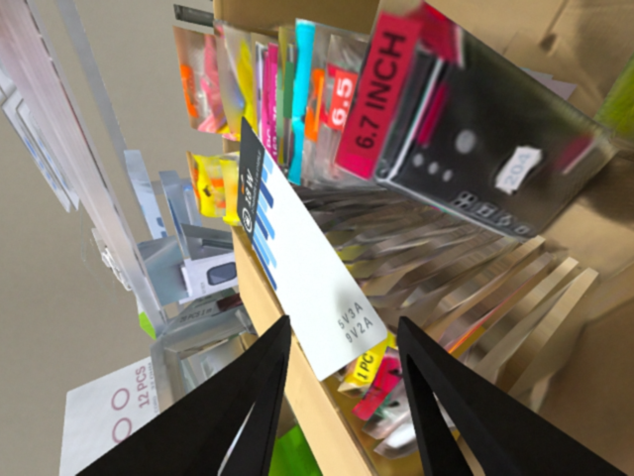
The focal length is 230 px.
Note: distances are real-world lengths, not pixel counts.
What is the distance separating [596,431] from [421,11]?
0.18 meters

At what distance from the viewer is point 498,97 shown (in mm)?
123

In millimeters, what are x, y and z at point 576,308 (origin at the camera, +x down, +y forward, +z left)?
(60, 181, -218)

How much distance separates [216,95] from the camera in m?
0.21

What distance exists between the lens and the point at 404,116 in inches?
5.16

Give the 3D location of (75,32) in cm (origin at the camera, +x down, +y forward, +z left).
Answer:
(-42.8, 52.5, 49.7)

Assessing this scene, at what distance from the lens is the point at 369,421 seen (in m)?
0.16

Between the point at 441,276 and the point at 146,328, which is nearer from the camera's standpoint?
the point at 441,276

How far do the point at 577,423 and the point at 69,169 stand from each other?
404 mm

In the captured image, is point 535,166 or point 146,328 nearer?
point 535,166

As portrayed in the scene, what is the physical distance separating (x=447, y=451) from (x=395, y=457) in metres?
0.12

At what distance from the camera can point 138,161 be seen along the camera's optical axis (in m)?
0.47

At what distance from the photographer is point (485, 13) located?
196 mm

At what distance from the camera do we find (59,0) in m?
0.49

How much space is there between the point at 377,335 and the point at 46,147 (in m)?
0.37

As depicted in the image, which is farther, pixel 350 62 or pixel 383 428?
pixel 383 428

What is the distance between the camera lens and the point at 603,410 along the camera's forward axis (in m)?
0.09
